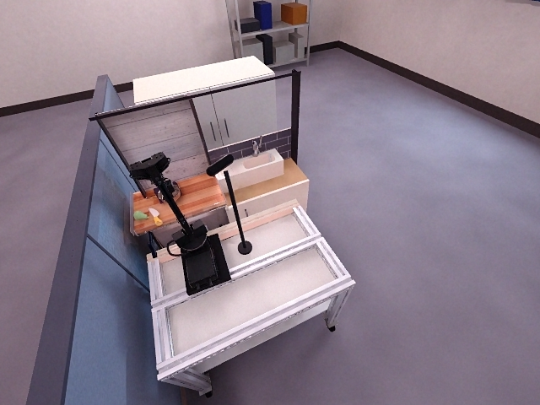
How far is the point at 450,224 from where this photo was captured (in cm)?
153.7

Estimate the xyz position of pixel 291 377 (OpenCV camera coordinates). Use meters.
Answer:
(0.095, 0.776, 1.048)

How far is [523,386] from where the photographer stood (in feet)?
3.240

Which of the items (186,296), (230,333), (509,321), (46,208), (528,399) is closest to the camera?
(230,333)

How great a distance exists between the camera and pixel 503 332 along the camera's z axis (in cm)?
112.1

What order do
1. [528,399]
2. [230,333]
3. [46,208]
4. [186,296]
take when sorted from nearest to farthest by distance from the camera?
1. [230,333]
2. [186,296]
3. [528,399]
4. [46,208]

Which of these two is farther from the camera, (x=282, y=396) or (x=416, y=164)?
(x=416, y=164)

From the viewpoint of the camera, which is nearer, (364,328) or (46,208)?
(364,328)

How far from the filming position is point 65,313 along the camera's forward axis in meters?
0.549

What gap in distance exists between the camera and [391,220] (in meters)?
1.584

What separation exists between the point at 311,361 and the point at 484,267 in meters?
1.109

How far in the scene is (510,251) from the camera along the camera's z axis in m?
1.390

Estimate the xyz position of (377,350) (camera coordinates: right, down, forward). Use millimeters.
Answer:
(499, 687, 1098)

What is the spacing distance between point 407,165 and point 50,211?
9.304 feet

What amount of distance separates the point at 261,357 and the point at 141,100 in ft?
5.007

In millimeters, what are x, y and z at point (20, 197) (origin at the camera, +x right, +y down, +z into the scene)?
(-2037, -38, 1933)

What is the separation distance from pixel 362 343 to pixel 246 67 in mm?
1799

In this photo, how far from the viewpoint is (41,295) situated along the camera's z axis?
136.4cm

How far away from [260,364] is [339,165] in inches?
59.82

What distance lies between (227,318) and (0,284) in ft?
5.317

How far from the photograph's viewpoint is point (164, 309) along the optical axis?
77.7cm

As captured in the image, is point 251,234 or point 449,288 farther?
point 449,288

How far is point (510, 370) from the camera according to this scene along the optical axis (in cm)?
102.3
